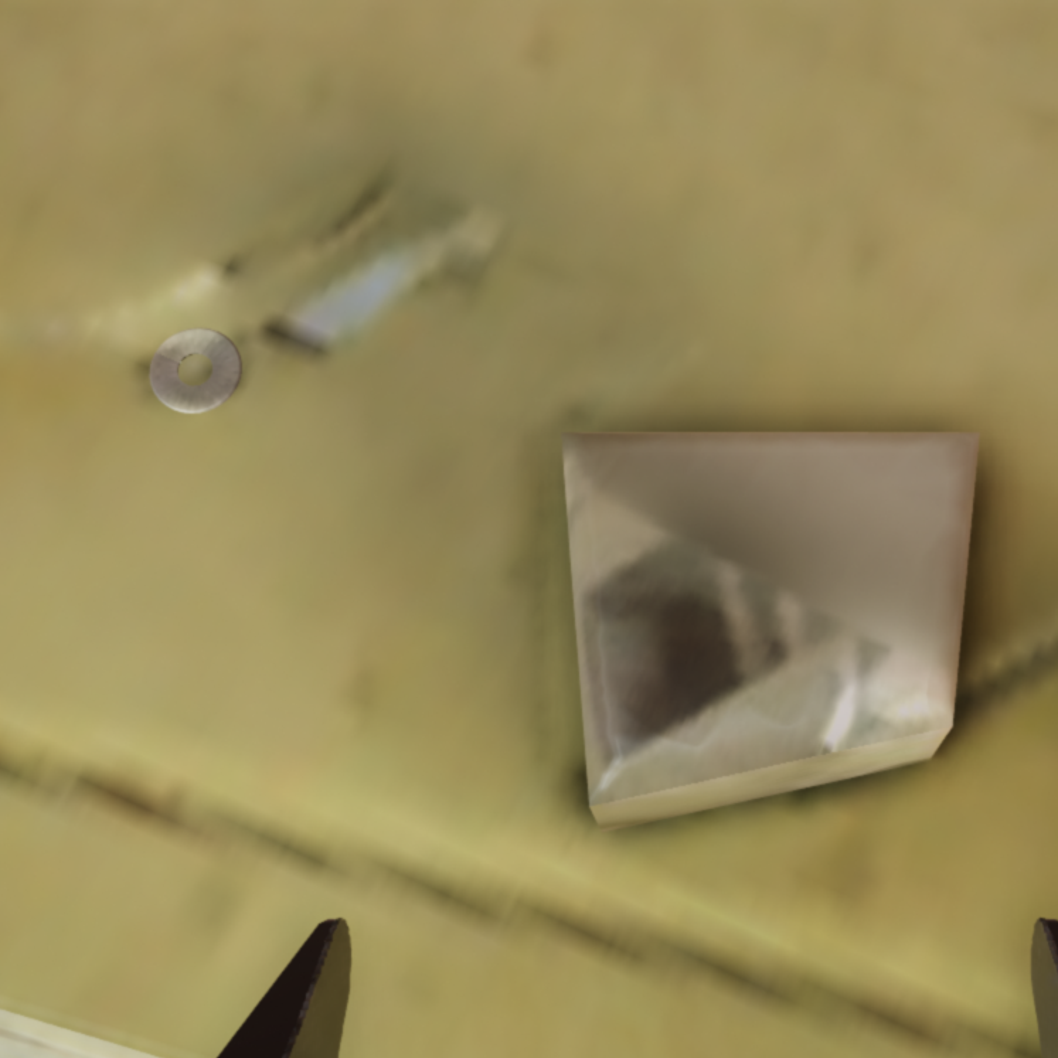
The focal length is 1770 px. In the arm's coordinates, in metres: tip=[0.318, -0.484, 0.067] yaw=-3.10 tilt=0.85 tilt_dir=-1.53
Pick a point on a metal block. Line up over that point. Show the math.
Metal block: at (798, 572)
Spot straight below the gripper: (697, 950)
Error right in the image ≈ 0.009 m
Error up in the image ≈ 0.034 m
Image right, in the arm's axes = (cos(yaw), sin(yaw)) = (cos(-3.10), sin(-3.10)) = (-0.999, -0.042)
Image up, in the arm's axes = (-sin(yaw), cos(yaw)) = (0.042, -0.999)
Move = error right × image right + error up × image up = 0.009 × (-0.999, -0.042) + 0.034 × (0.042, -0.999) = (-0.008, -0.034) m
Target = tip + move = (0.318, -0.484) + (-0.008, -0.034) = (0.310, -0.518) m
Length of the move = √((-0.008)² + (-0.034)²) = 0.035 m
Lined up already (within 0.02 m)? 0.035 ≥ 0.02, so no
